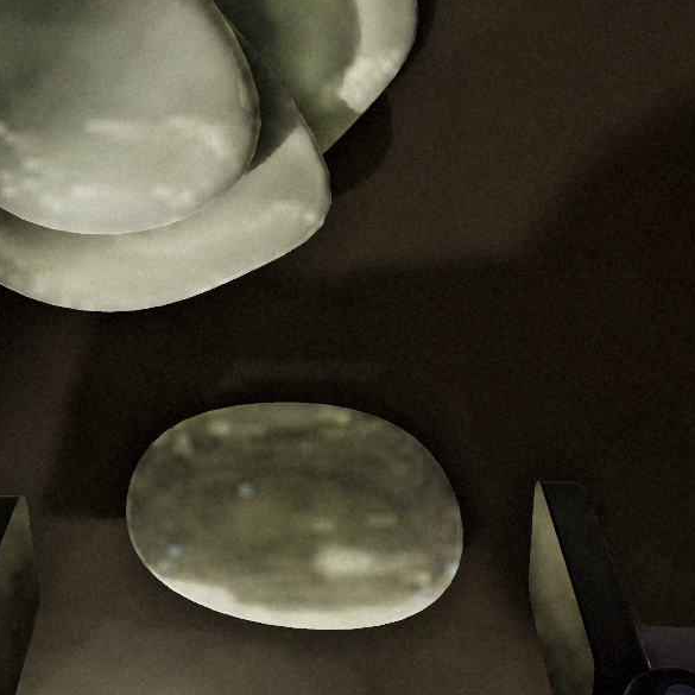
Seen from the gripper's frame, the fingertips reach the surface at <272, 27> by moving 0.2 cm left, 6.4 cm up and 4.6 cm forward.
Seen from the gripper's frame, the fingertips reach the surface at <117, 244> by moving 2.5 cm left, 3.8 cm up and 1.4 cm forward.
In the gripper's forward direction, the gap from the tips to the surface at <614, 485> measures 1.4 cm.
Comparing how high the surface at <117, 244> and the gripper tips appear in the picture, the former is higher.
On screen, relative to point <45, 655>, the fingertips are higher.
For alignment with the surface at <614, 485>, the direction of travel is right.
